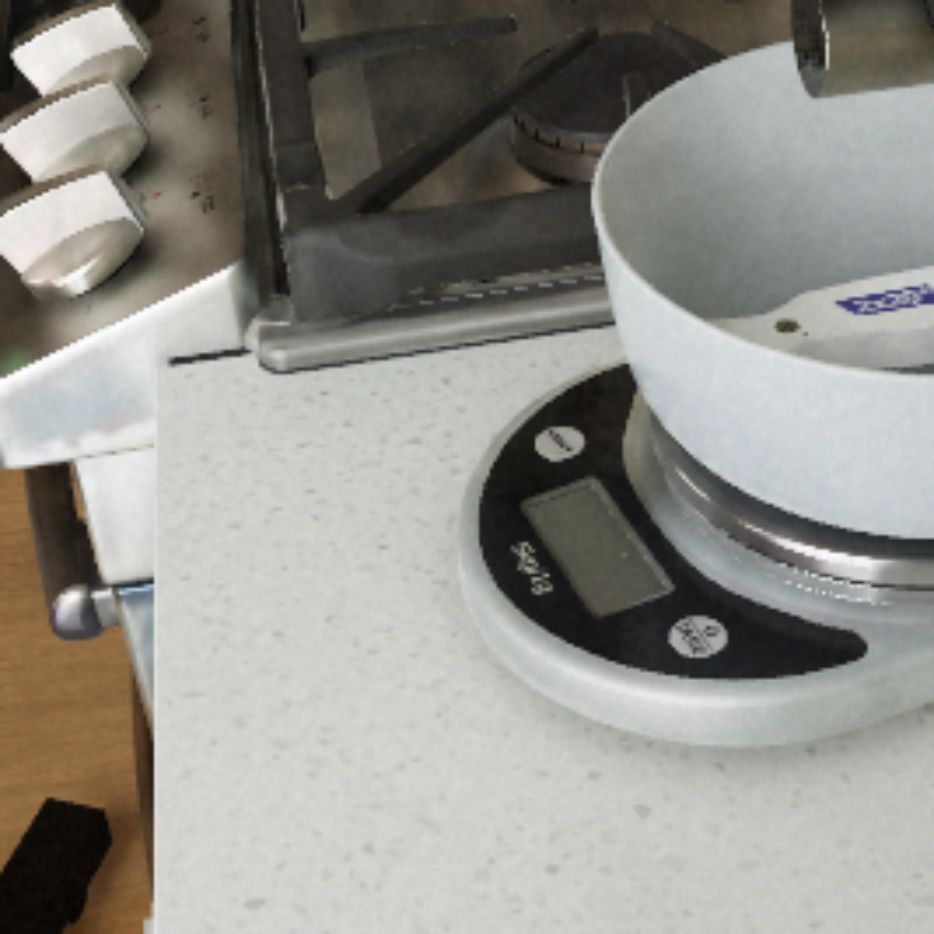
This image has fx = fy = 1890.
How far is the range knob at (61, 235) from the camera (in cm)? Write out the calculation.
Physical span ≈ 5.1 cm
Edges: (13, 267), (131, 189)
Span in pixels = √((131 - 13)² + (267 - 189)²) = 141 px
Distance = focal length · physical span / span in pixels = 1890 · 5.1 / 141 = 68.4 cm
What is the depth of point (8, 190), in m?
0.760
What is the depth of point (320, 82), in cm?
87.4
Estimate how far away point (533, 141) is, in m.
0.759
